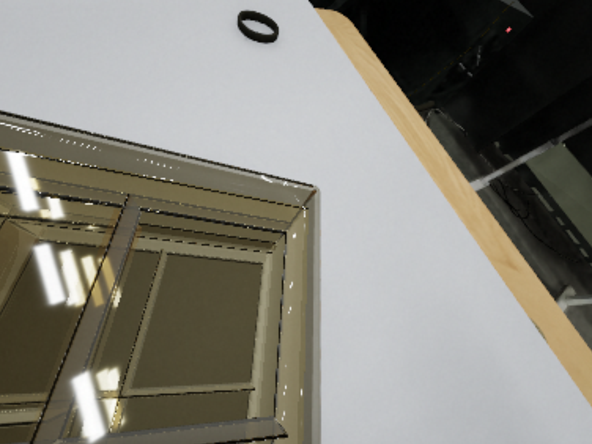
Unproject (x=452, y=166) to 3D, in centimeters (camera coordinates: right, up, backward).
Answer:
(23.0, 8.2, -33.1)

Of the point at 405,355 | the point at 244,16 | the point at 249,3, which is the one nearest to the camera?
the point at 405,355

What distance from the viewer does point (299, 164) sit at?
22.3 cm

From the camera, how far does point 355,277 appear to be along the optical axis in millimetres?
194

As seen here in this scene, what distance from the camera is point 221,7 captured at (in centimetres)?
27.7

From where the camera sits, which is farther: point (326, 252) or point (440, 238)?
point (440, 238)

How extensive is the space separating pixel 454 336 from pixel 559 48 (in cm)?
166.4

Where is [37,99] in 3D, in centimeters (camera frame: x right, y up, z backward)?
(-17.7, 8.4, -17.5)

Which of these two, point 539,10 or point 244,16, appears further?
point 539,10

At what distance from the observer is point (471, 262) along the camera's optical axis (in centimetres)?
24.2

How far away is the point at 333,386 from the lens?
0.157m

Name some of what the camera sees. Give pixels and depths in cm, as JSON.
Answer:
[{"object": "dark ring", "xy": [259, 37], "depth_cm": 26.7}]

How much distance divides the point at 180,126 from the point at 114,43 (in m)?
0.097

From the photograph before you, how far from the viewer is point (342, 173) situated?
234 mm

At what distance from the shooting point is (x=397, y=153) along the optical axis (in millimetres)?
274

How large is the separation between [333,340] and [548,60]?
1747mm

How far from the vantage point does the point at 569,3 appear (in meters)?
0.959

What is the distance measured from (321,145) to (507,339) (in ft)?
0.861
